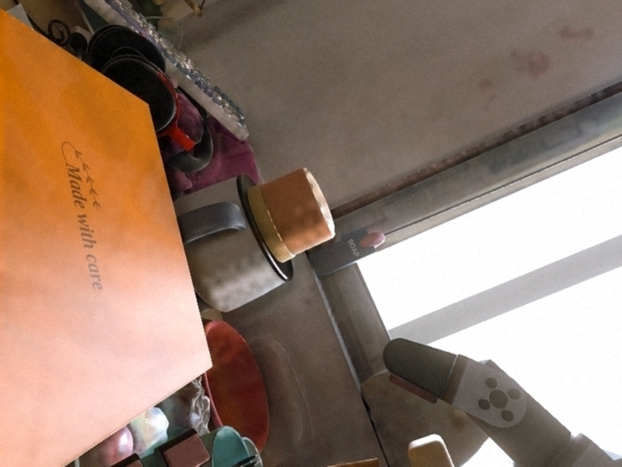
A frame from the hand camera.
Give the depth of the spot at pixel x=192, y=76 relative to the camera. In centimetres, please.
Roughly 64.7 centimetres.
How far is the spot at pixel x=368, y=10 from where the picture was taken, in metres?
Roughly 0.835 metres.
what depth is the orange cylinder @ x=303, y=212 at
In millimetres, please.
Roughly 479 millimetres.
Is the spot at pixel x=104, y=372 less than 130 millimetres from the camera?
No.
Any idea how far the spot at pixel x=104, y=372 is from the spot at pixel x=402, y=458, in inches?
Roughly 17.9 inches.
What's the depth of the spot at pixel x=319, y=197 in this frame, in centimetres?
Roughly 48.7 centimetres.
